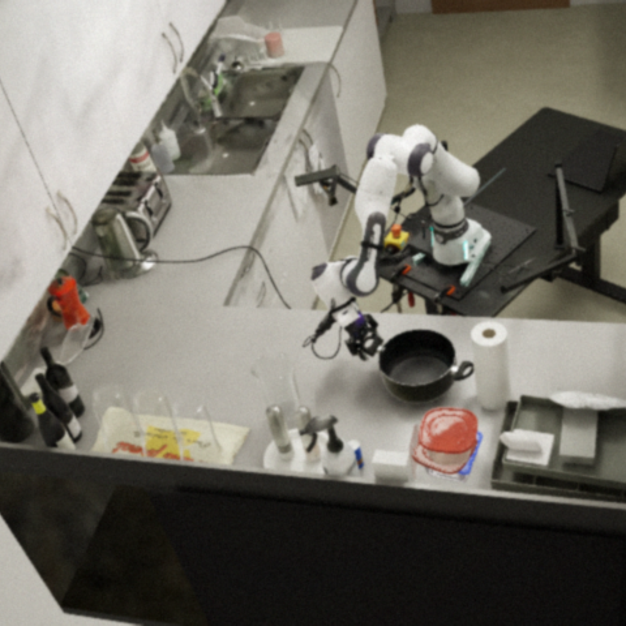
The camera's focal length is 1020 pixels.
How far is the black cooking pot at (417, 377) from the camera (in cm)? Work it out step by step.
Actual span ≈ 25.6 cm
Edge pixels: (382, 380), (449, 339)
Apparent span = √((449 - 382)² + (380 - 339)²) = 79 px
Depth = focal length × actual span / apparent span = 1020 × 25.6 / 79 = 330.5 cm
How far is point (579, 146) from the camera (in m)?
4.057
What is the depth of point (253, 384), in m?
3.410
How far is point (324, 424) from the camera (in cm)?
284.1
